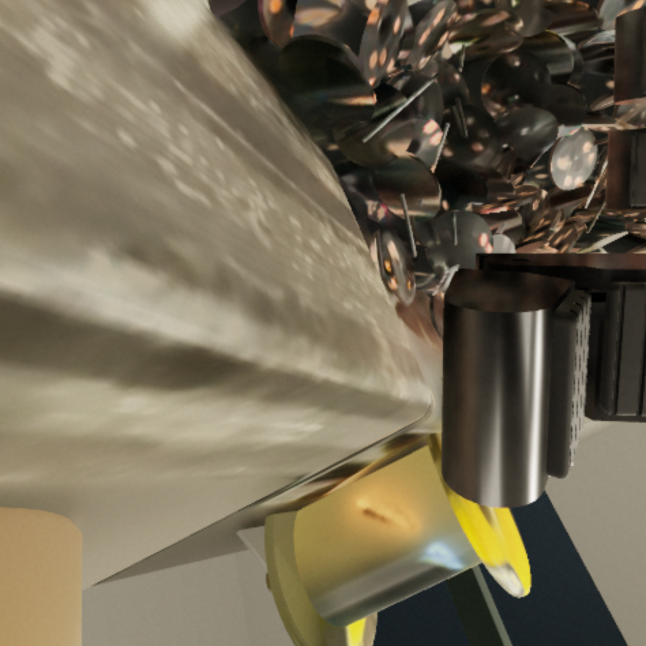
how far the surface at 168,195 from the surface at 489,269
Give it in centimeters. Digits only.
5.0

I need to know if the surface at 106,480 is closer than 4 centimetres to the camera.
nope

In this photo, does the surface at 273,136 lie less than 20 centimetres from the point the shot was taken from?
yep

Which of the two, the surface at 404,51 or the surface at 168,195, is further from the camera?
surface at 404,51

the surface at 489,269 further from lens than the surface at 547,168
nope

